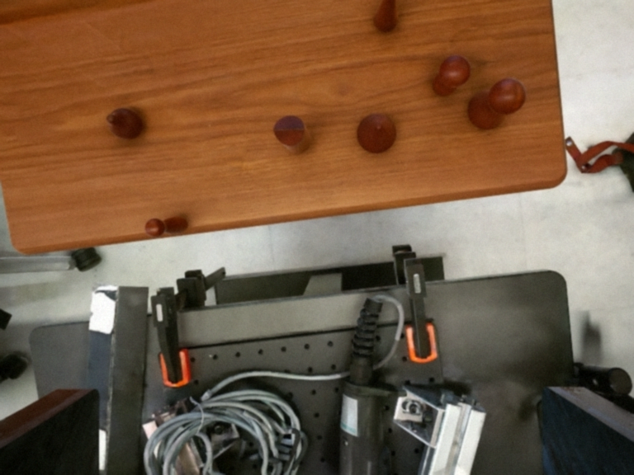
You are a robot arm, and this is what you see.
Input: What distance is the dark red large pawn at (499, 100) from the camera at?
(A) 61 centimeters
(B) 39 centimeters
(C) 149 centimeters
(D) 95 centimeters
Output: (B) 39 centimeters
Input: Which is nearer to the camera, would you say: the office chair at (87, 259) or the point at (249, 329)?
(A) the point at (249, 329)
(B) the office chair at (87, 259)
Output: (A) the point at (249, 329)
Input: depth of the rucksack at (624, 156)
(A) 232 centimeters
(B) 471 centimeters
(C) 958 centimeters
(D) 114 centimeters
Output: (D) 114 centimeters
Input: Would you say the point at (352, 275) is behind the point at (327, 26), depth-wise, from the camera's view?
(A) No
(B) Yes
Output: (B) Yes
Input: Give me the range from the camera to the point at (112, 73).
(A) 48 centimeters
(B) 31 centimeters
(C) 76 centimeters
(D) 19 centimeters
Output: (A) 48 centimeters
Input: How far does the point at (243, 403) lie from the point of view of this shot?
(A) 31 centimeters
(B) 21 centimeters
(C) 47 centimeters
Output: (C) 47 centimeters
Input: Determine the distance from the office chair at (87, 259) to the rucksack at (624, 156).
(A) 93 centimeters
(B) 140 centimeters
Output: (B) 140 centimeters
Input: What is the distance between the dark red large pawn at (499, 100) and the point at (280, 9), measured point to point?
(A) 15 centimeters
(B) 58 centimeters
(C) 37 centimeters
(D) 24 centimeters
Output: (D) 24 centimeters
